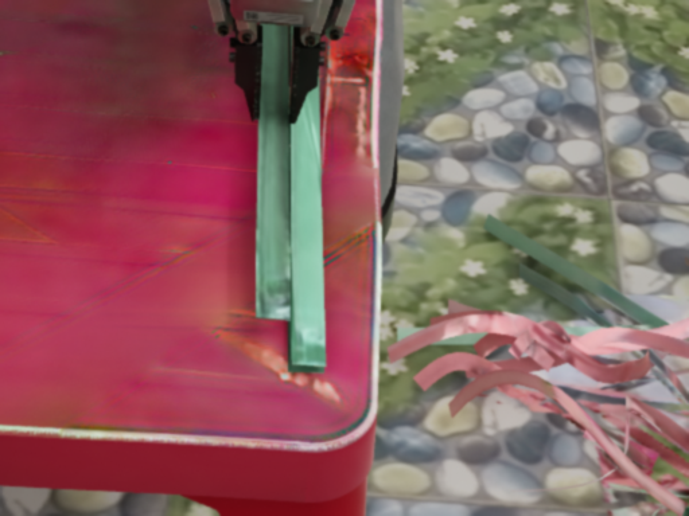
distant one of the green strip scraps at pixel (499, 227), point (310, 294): green strip scraps at pixel (499, 227)
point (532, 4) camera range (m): 1.94
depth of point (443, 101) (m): 1.80
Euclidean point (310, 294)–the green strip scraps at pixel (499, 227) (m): 0.79
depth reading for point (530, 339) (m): 1.44
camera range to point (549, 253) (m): 1.60
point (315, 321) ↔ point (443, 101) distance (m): 0.97
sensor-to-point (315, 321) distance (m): 0.86
